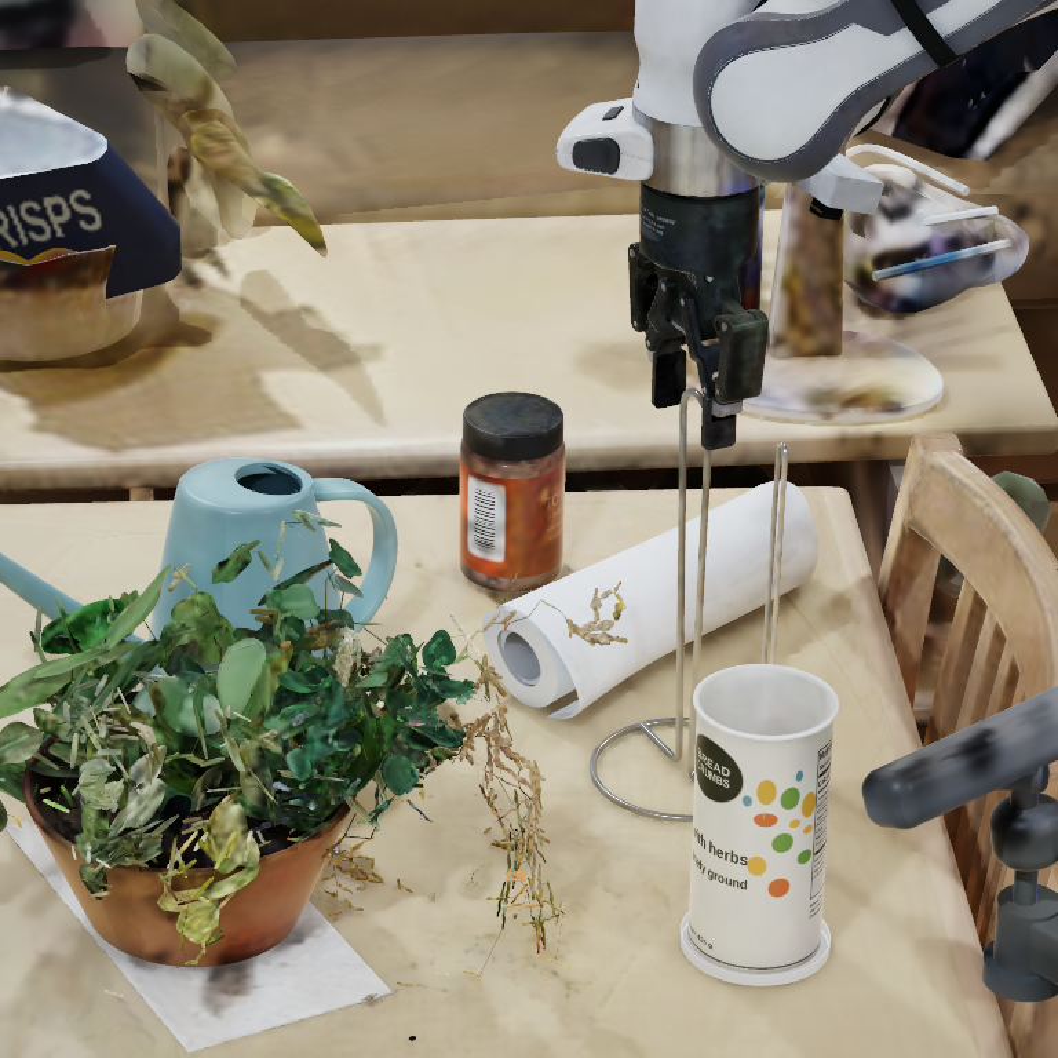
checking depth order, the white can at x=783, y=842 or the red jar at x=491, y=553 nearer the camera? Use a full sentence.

Between the white can at x=783, y=842 and the red jar at x=491, y=553, the one closer to the camera is the white can.

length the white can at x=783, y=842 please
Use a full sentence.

Tip to tip, the white can at x=783, y=842 measures about 0.19 m.

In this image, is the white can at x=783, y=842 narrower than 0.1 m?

yes

